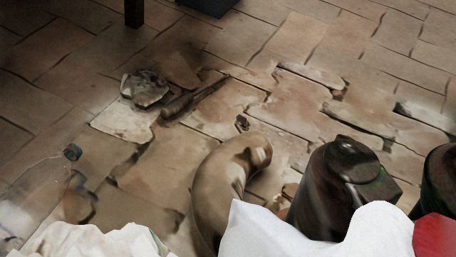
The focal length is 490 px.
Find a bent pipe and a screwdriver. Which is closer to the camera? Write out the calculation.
Bent pipe: at (218, 191), depth ≈ 82.9 cm
Screwdriver: at (168, 108), depth ≈ 101.5 cm
Comparison: 82.9 < 101.5
Answer: bent pipe
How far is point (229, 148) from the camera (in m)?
0.903
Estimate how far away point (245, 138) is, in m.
0.929
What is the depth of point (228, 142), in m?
0.921
